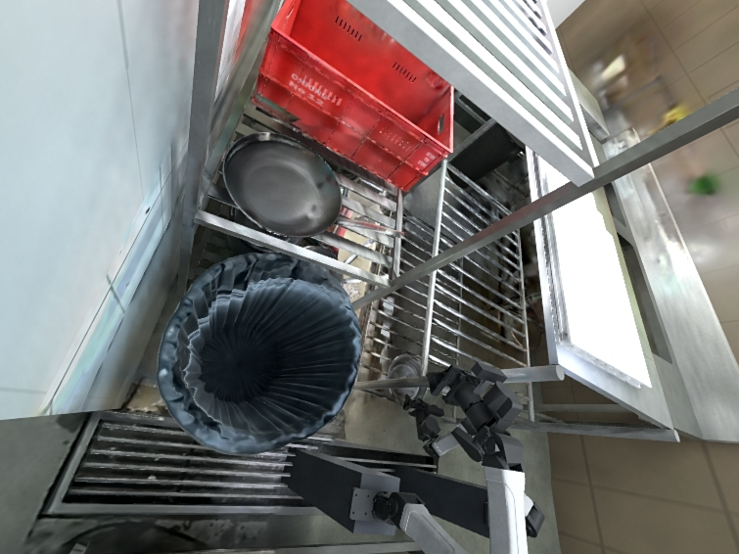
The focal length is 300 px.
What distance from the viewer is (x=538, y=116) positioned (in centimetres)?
48.9

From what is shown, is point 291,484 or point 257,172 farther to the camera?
point 291,484

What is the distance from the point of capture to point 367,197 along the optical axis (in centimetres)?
104.7

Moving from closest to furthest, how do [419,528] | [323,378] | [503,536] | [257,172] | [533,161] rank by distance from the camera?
1. [503,536]
2. [419,528]
3. [257,172]
4. [323,378]
5. [533,161]

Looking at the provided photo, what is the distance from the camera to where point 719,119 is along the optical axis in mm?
390

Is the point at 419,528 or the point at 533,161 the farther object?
the point at 533,161

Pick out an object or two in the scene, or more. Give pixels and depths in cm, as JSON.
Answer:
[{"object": "steel drying rack", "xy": [623, 392], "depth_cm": 90.1}, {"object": "bagged blue garbage bin", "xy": [225, 351], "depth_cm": 121.3}, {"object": "floor drain grate", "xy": [121, 417], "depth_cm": 107.8}, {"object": "black frying pan", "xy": [267, 184], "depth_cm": 84.7}, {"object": "white tray", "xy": [579, 301], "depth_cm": 83.3}]

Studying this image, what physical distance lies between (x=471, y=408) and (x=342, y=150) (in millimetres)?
861

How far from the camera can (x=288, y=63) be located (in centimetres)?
79.2

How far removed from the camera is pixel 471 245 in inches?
27.76

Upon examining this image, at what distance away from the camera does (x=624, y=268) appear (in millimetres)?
1318

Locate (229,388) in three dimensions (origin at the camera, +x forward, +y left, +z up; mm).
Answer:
(1163, 542, -429)

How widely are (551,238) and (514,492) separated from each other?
67.6 cm

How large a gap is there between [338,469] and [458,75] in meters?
1.112

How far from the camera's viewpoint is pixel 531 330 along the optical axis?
2501 millimetres

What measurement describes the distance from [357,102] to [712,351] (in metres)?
2.203

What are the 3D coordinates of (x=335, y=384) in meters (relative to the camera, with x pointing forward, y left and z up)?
(0.884, 0.102, -0.314)

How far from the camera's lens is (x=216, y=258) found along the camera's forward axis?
1283 mm
